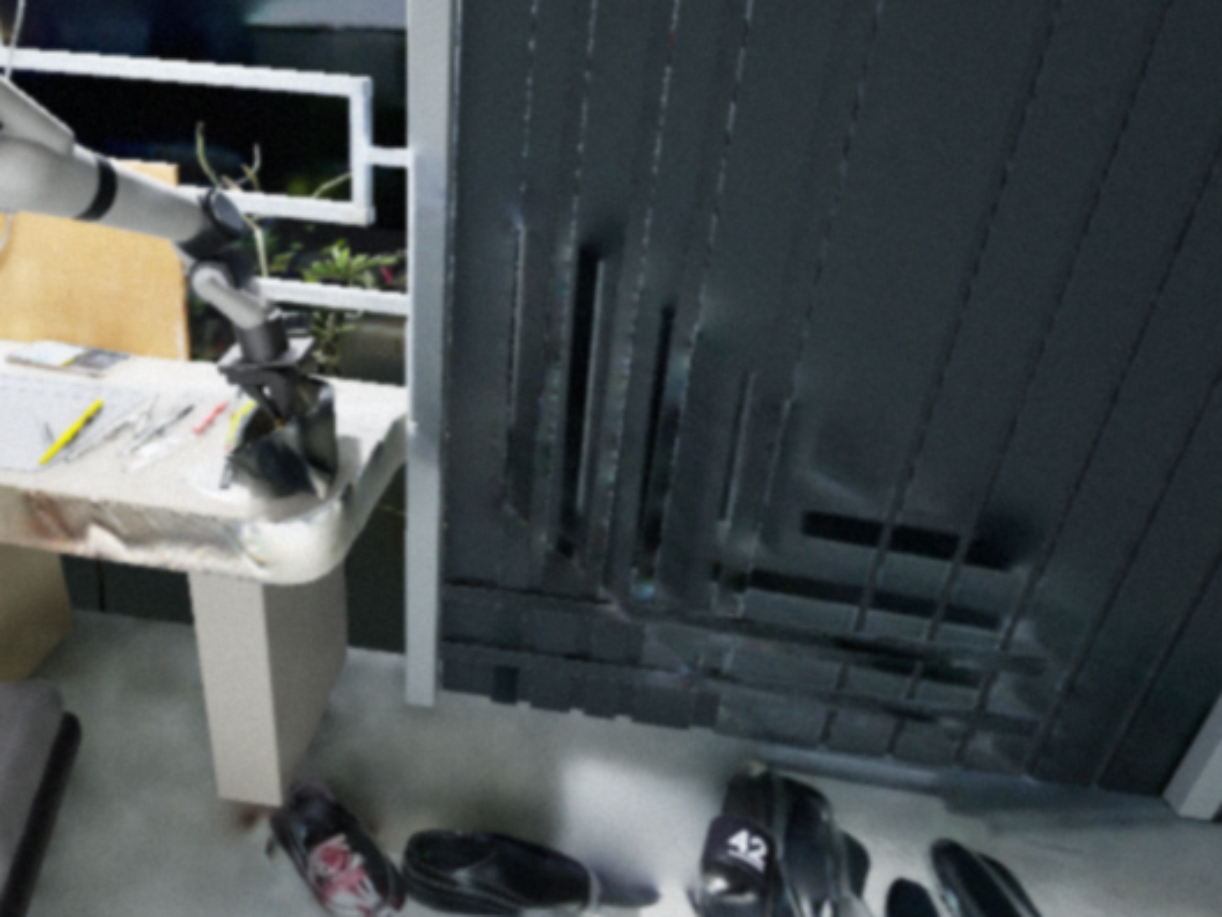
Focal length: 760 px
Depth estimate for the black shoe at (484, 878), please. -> 39.9 inches.
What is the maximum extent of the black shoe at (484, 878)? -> 10.2 inches.
